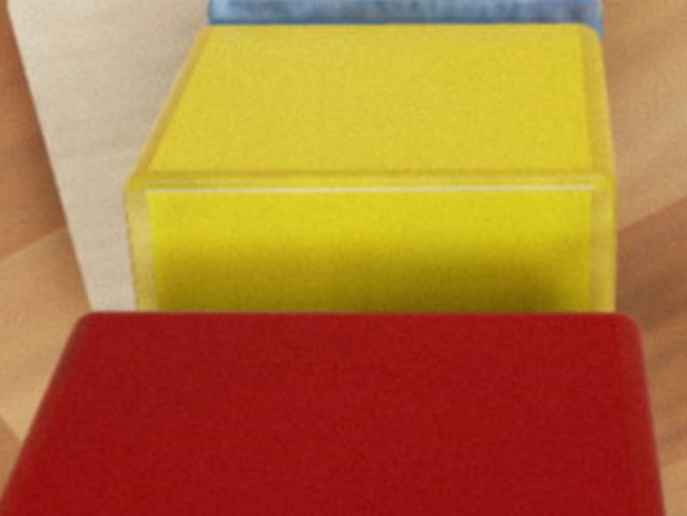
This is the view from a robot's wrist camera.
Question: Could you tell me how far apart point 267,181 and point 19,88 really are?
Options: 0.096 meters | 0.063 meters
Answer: 0.096 meters

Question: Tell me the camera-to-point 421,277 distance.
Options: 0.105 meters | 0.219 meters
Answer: 0.105 meters

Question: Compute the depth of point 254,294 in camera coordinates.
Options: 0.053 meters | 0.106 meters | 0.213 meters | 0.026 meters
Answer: 0.106 meters

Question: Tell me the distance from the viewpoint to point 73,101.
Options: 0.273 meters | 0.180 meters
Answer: 0.180 meters

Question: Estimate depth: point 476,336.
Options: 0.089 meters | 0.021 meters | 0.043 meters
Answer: 0.089 meters

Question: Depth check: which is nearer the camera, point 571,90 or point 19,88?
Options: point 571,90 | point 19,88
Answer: point 571,90

